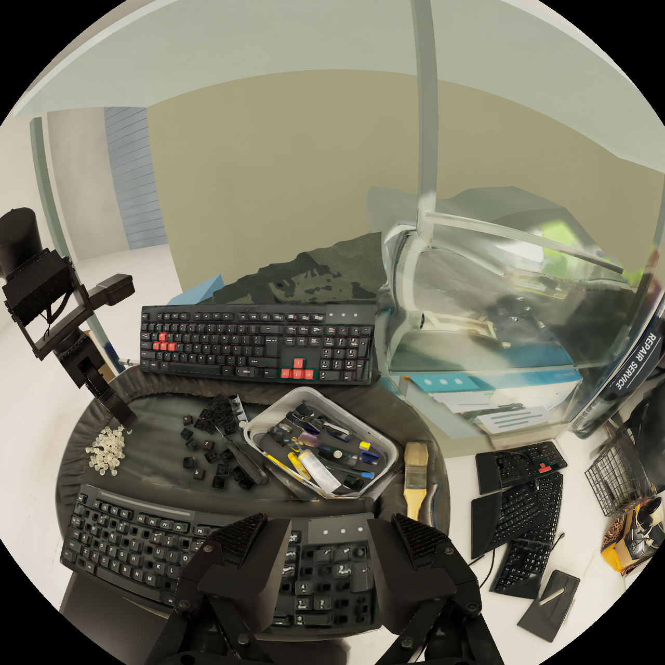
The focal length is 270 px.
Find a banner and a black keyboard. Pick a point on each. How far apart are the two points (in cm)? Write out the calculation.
Banner: pixel (613, 388), depth ≈ 45.0 cm
Black keyboard: pixel (329, 338), depth ≈ 41.9 cm
Difference across the image ≈ 81.0 cm
Depth difference = 45.0 - 41.9 = 3.1 cm
Total distance = sqrt(difference across the image^2 + depth difference^2) = sqrt(81.0^2 + 3.1^2) = 81.1 cm
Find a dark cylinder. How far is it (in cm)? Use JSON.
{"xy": [351, 457], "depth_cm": 32.0}
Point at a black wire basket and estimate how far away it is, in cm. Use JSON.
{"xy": [598, 482], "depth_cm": 46.2}
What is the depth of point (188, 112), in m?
0.55
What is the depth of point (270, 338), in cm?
42.2
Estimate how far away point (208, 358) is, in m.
0.43
